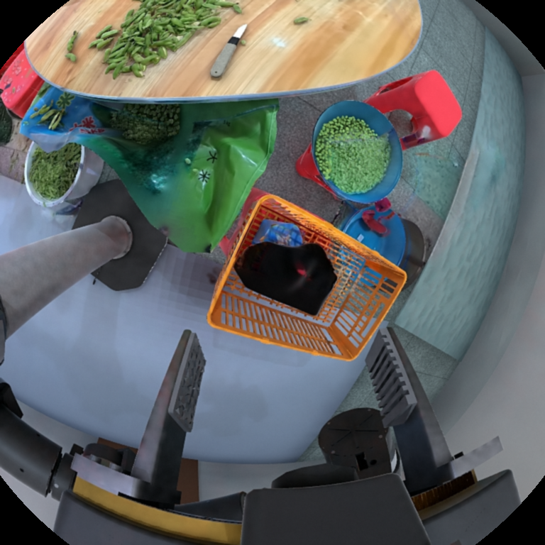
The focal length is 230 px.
Prompt: From the camera, how far is the orange plastic crate at [341, 340]? No need to be exact. Tell me briefly.
Response: Close to 77cm.

Prompt: From this vantage point, how far off is the red stool at [417, 96]? No need to be exact. Tell me briefly.
Response: Close to 65cm.

Prompt: Compute the depth of the black bag at [285, 274] in camera coordinates. No need to be exact. Answer in a sentence.
Response: It's 61cm away.

Prompt: Say which is nearer to the lens: the shelled beans at [362, 162] or pixel [223, 397]. Answer in a sentence.
Response: The shelled beans at [362, 162] are nearer.

Prompt: Could you check which is nearer to the camera, pixel [152, 275] or the white tub at [80, 187]? Answer in a sentence.
Response: The closer one is the white tub at [80, 187].

Prompt: What depth does the camera see pixel [81, 95] at? No need to be exact. Tell me briefly.
Response: Roughly 25cm from the viewpoint.

Prompt: What's the range from the camera to pixel [358, 353]? No need to be exact. Answer in a sentence.
Response: It's 68cm away.

